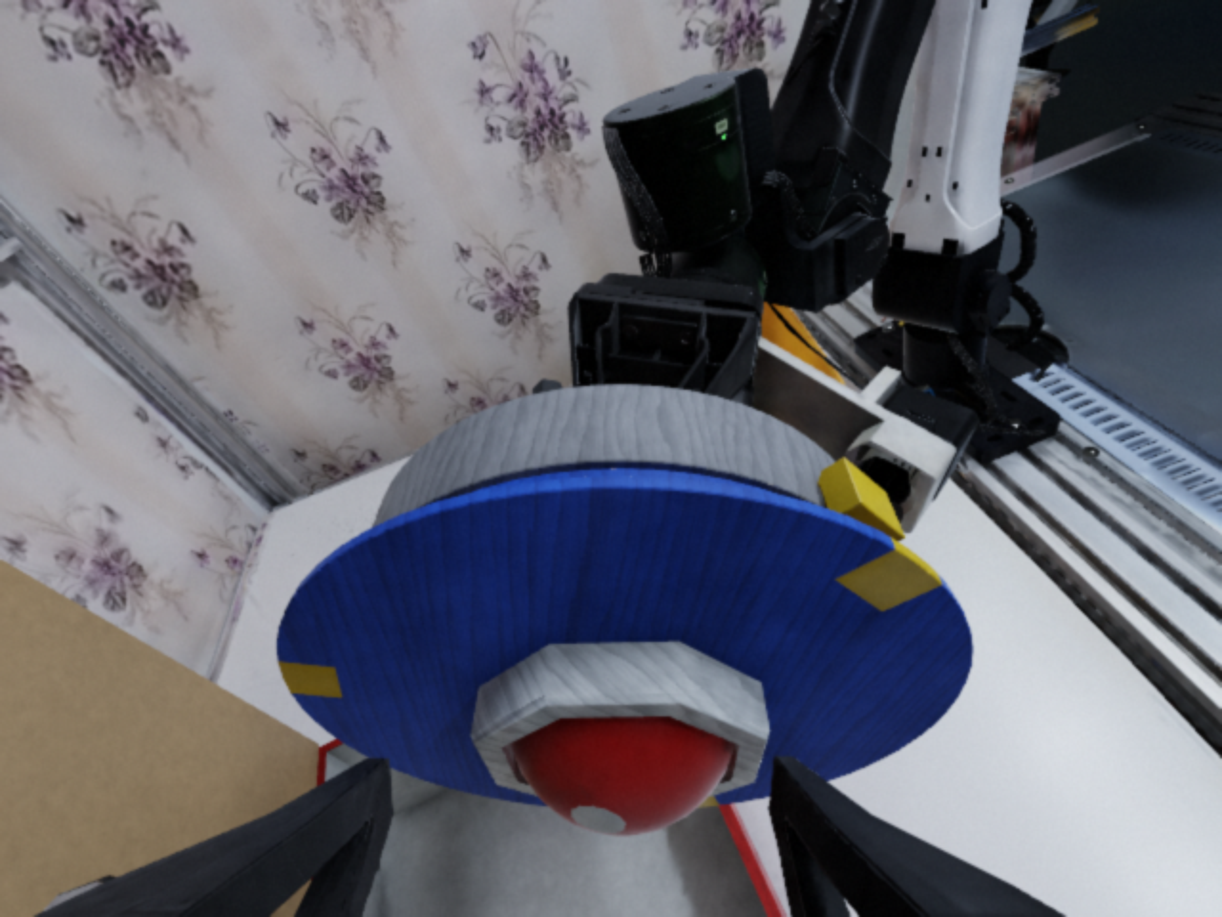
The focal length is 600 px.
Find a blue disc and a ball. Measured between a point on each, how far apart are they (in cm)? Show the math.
Blue disc: pixel (585, 587), depth ≈ 12.3 cm
Ball: pixel (596, 784), depth ≈ 13.5 cm
Difference in the image plane ≈ 4.7 cm
Depth difference = 13.5 - 12.3 = 1.2 cm
Distance = √(difference in the image plane² + depth difference²) = √(4.7² + 1.2²) = 4.9 cm
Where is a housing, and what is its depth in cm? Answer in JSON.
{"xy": [722, 438], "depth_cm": 13.2}
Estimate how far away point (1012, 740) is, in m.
0.349
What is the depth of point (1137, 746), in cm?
32.9
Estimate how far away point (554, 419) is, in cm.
13.4
